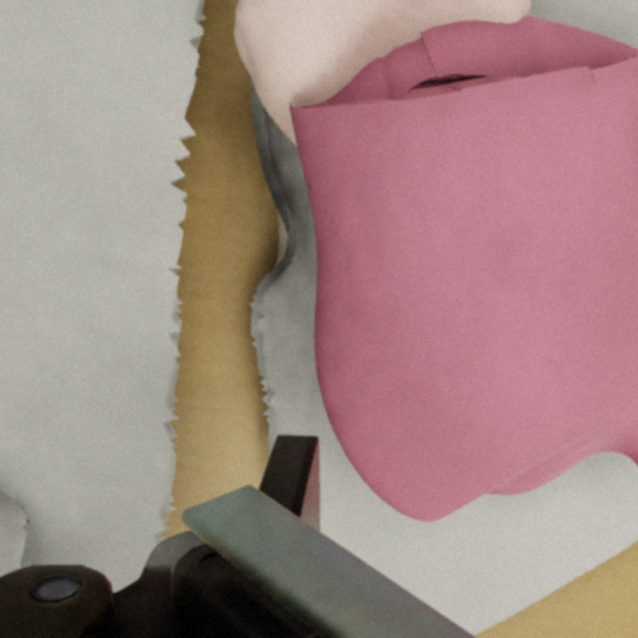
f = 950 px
How far in the gripper's pointing direction does the point at column 465, row 367 lie beyond the fingertips? Answer: Roughly 6.7 cm
Do you know how far the fingertips are from the point at column 88, row 180? Answer: Roughly 15.8 cm
How far would my fingertips travel in a straight line to get to the point at column 612, row 314? Answer: Roughly 9.7 cm
How far left or right should I steer the arm to line up with the point at column 465, row 367? Answer: Left 1.3 cm
